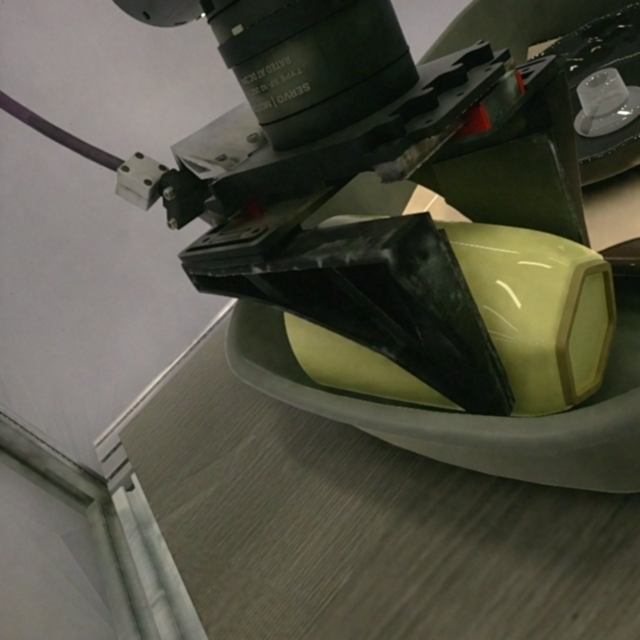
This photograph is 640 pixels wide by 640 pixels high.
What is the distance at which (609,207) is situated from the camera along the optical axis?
0.306m

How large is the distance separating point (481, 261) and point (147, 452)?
0.313 meters

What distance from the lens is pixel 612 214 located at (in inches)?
11.84

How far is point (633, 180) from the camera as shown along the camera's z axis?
30.8 cm

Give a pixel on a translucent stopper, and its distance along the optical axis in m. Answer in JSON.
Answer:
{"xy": [613, 99], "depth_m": 0.332}

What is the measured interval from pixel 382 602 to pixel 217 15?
220 mm

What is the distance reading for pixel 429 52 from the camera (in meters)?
0.415

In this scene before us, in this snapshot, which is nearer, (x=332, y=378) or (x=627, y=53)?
(x=332, y=378)

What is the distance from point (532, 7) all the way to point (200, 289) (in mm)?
342

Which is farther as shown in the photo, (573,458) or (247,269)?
(247,269)

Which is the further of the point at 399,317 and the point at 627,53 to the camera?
the point at 627,53

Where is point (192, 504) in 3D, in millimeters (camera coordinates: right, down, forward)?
(-76, 109, 366)

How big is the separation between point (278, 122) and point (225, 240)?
0.044 metres

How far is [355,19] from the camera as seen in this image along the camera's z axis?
18.5 centimetres

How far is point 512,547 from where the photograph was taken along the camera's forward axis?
0.745 feet

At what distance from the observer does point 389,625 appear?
0.774ft

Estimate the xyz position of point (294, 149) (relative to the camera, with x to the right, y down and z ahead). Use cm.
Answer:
(-0.8, -5.6, 20.4)

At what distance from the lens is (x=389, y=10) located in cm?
19.6
